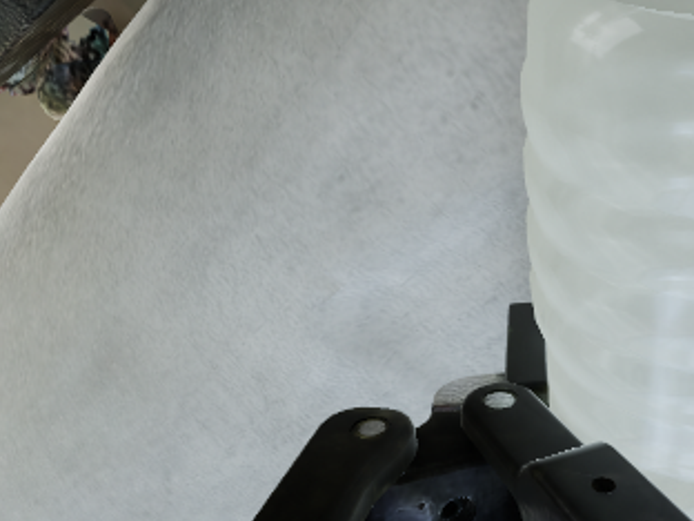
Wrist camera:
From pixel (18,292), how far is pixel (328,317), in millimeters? 119
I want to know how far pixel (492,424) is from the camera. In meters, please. 0.110
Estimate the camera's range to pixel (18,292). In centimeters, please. 28.1
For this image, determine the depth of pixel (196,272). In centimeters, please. 22.5
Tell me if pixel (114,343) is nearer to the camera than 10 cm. nope
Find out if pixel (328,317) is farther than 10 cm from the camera yep
